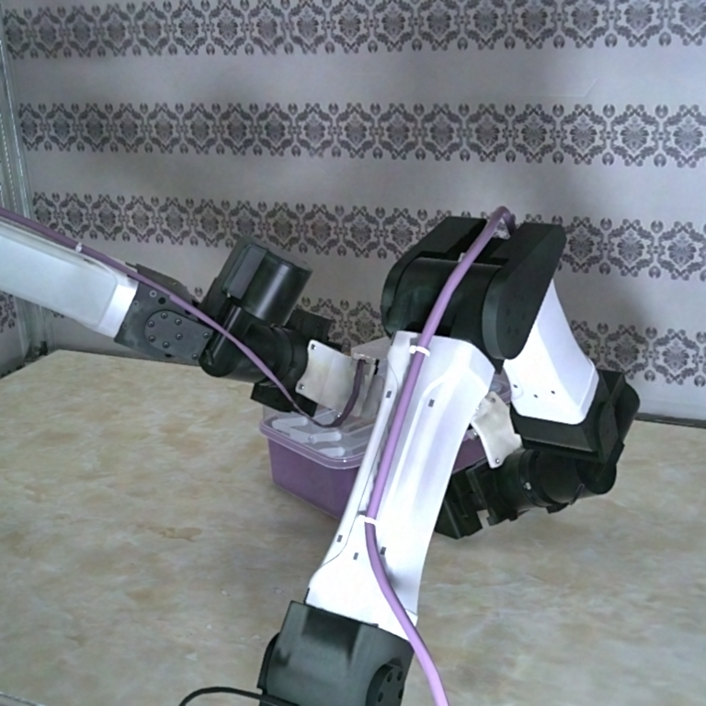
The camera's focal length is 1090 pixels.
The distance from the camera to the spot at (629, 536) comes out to 1.08 m.
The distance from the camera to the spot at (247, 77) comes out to 1.46 m.
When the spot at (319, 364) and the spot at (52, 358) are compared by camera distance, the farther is the spot at (52, 358).
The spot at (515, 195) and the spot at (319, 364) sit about 0.45 m from each other.
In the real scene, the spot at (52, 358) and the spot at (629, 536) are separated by 0.96 m, point to point.
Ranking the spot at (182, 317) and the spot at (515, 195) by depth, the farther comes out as the spot at (515, 195).
